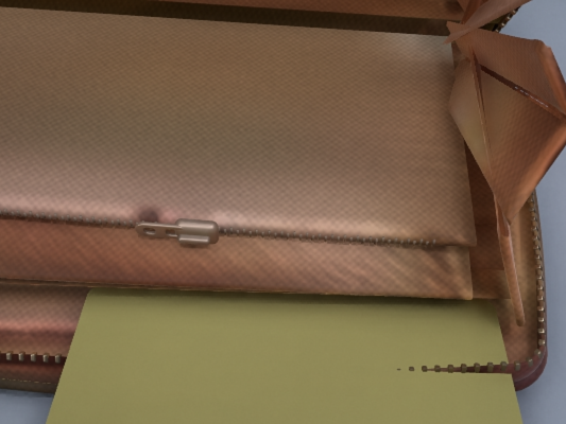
Need depth of the surface at (89, 207) from the camera. A rough figure will do. Reply in plain English.
=> The distance from the camera to the surface at (89, 207) is 13 centimeters.
The surface at (234, 207): less than 20 centimeters from camera?
=> yes
Checking: how far is the surface at (89, 207) from the surface at (244, 118)? A rough figure will do. Reply in plain English.
=> Measured in 3D, the distance from the surface at (89, 207) to the surface at (244, 118) is 4 centimeters.
what is distance of the surface at (448, 283) to the camera
A rough figure will do. Reply in plain English.
=> Looking through the camera, the surface at (448, 283) is about 13 centimeters away.
camera to the surface at (126, 338) distance pls
A rough figure will do. Reply in plain English.
=> The surface at (126, 338) sits 13 centimeters from the camera.
